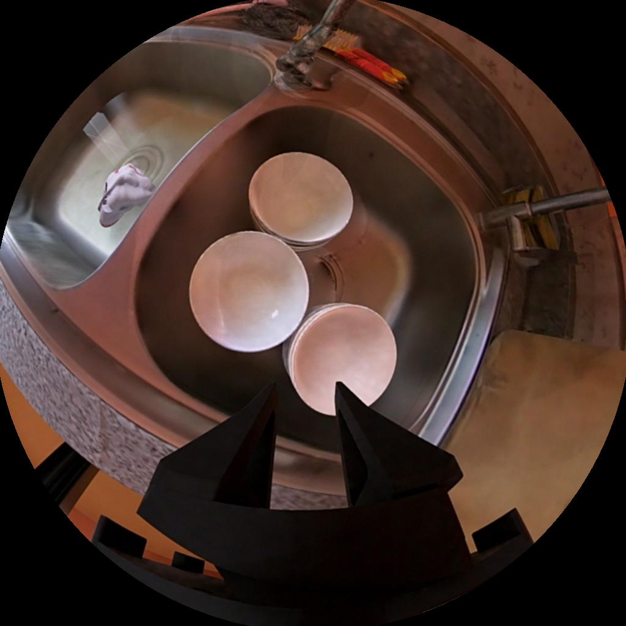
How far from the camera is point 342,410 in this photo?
0.290 feet

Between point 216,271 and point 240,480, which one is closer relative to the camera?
point 240,480

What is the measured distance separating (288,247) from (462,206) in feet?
0.780

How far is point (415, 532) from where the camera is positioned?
0.077ft

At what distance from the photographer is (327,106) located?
167 millimetres

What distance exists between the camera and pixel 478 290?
0.766 feet

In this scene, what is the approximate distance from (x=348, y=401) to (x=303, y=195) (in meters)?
0.268

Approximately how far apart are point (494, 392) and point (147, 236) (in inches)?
14.46

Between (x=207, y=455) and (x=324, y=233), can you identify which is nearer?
(x=207, y=455)

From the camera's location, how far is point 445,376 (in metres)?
0.220

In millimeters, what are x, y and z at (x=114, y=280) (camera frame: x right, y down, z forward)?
(-161, -26, 126)

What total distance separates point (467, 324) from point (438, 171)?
0.199 meters

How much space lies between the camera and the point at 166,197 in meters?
0.134

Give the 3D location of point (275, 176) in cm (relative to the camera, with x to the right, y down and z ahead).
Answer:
(-4.7, -16.9, 23.5)

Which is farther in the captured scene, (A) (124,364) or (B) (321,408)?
(B) (321,408)

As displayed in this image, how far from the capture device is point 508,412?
5.90 inches

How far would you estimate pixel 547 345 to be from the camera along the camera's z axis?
137 mm
